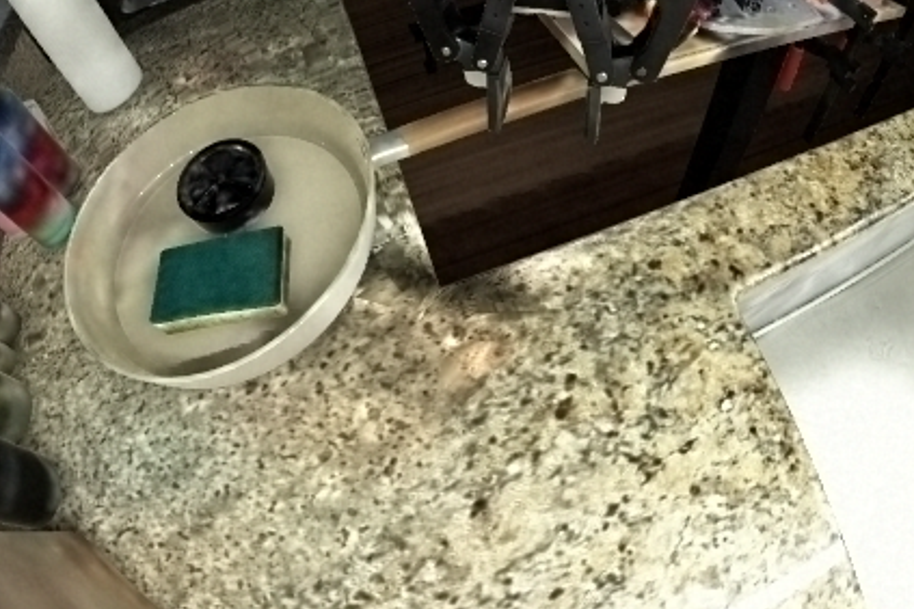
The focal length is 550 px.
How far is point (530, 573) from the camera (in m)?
0.288
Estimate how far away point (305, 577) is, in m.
0.309
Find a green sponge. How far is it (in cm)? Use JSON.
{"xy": [225, 281], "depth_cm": 41.3}
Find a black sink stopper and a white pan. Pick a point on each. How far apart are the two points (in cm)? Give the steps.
Black sink stopper: pixel (249, 204), depth: about 44.6 cm
White pan: pixel (117, 232), depth: about 48.4 cm
Difference in the image plane: about 15.1 cm
Depth difference = 48.4 - 44.6 = 3.8 cm
Total distance = sqrt(difference in the image plane^2 + depth difference^2) = sqrt(15.1^2 + 3.8^2) = 15.6 cm
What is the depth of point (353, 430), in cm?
35.8
